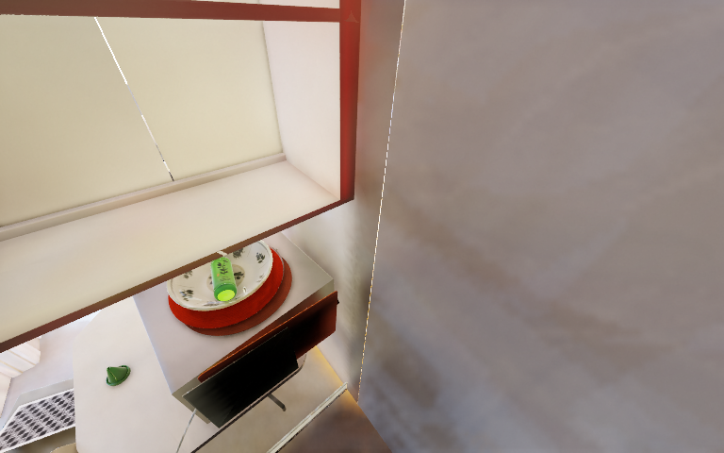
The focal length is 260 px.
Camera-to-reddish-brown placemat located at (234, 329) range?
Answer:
79.8 centimetres.
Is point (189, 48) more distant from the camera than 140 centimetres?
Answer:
No.
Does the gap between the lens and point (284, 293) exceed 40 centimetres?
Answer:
Yes.
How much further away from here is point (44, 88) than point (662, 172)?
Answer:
20.5 centimetres.
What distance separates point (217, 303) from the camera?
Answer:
83.8 centimetres.
